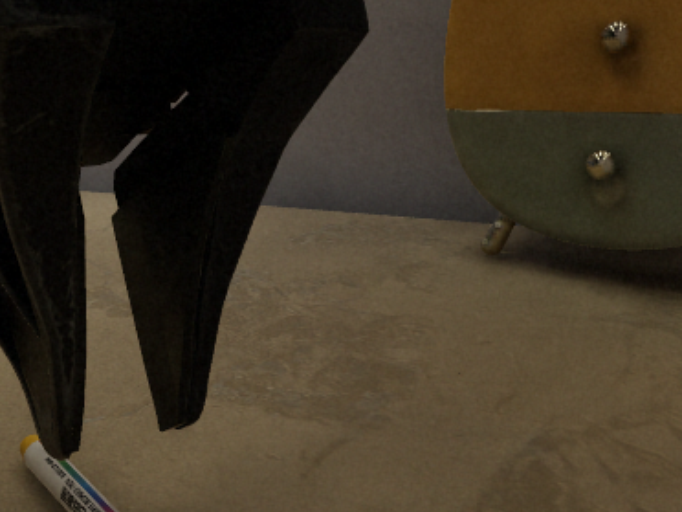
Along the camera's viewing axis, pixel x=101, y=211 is 67.8 cm out.
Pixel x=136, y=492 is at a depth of 26.6 cm.
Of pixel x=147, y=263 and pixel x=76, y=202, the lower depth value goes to pixel x=76, y=202.
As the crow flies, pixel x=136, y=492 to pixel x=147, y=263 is 8.5 cm.
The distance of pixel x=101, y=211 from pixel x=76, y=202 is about 51.9 cm.
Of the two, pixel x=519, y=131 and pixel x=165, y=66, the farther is pixel x=519, y=131.
